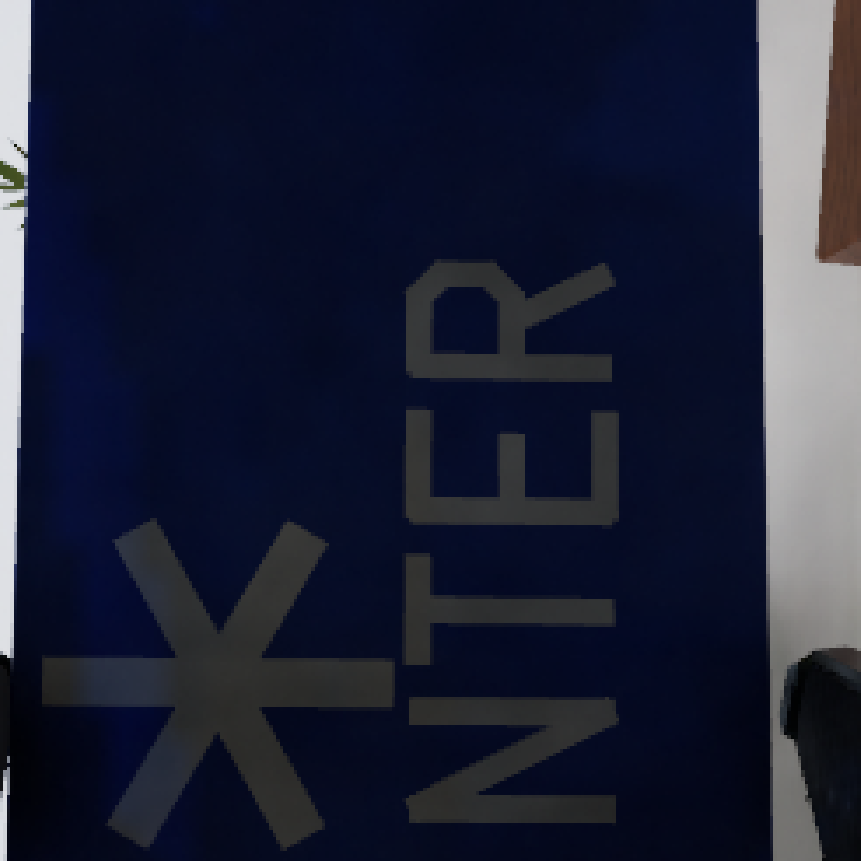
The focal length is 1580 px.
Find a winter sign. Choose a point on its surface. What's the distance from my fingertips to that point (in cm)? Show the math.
Where the fingertips would meet: at (396, 687), depth ≈ 10.3 cm
Winter sign: at (264, 519), depth ≈ 10.0 cm
Ahead = object depth - fingertip depth = 10.0 - 10.3 = -0.3 cm
Right of the fingertips ≈ -0.8 cm
Down from the fingertips ≈ -1.1 cm
Distance = √(ahead² + right² + down²) = √((-0.3)² + (-0.8)² + (-1.1)²) = 1.4 cm
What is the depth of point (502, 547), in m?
0.101
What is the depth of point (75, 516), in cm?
10.0
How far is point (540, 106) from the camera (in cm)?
10.4
